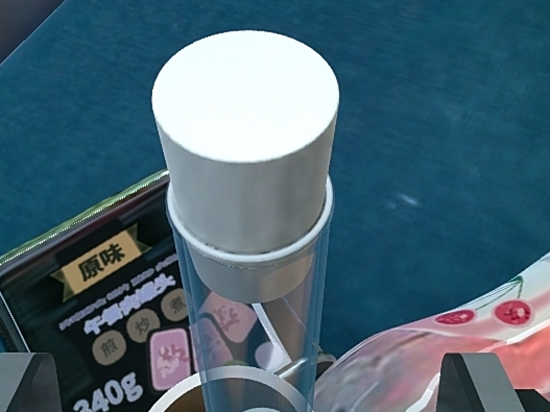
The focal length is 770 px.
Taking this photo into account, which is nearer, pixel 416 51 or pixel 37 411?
pixel 37 411

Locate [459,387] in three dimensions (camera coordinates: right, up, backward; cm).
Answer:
(2.5, -2.4, -10.3)

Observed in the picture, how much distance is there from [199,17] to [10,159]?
12.4 cm

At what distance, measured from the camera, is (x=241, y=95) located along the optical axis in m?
0.08

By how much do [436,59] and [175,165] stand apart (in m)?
0.31

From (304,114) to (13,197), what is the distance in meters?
0.30

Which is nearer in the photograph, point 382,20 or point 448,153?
point 448,153

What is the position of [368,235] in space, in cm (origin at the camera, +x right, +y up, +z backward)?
(3.9, -1.2, -32.0)

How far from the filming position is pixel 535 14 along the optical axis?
38.6cm

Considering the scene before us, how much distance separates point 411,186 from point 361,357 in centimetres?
12.2

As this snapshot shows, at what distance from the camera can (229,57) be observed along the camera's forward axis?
0.08 metres

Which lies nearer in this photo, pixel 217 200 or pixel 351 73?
pixel 217 200

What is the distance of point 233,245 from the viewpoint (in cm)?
8.7

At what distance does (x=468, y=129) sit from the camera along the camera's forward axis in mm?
347

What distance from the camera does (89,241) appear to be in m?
0.27

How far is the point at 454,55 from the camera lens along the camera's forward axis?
37.5 cm

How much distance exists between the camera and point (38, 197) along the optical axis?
34.9 cm

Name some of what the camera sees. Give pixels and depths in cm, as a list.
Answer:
- clear tube (264, 355): 10.7 cm
